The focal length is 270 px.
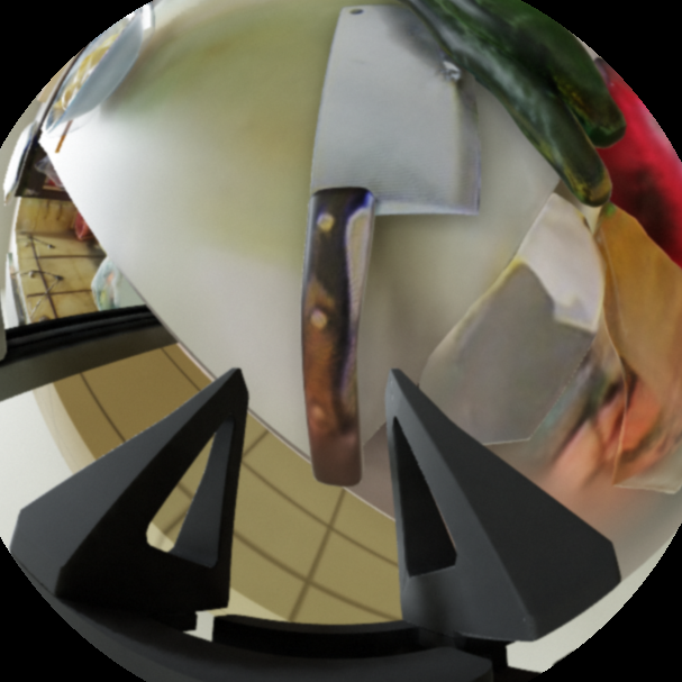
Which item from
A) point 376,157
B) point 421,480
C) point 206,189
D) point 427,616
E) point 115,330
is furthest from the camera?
point 115,330

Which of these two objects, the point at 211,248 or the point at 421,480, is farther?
the point at 211,248

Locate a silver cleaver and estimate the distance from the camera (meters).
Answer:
(371,164), 0.105 meters

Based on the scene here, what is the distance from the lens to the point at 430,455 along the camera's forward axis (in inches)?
1.80

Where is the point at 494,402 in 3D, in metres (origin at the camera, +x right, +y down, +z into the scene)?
(0.078, 0.031, 0.117)

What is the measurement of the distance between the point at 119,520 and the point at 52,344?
0.646 m

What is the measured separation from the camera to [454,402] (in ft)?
0.413

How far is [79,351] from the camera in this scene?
1.329 ft

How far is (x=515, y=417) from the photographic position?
0.114m

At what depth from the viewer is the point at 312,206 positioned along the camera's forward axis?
10.3 centimetres

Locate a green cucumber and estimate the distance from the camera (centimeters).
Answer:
(574,167), 7.4 centimeters

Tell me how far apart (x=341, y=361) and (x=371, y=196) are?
0.234 ft

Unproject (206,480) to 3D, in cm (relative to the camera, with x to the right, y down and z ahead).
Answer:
(-4.0, 4.1, 6.5)

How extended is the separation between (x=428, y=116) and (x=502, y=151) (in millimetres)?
42

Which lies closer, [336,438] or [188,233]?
[336,438]

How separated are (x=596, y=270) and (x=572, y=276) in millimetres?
17

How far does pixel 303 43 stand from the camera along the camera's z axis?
0.101 m

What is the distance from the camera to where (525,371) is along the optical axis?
10.9cm

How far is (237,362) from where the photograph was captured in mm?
154
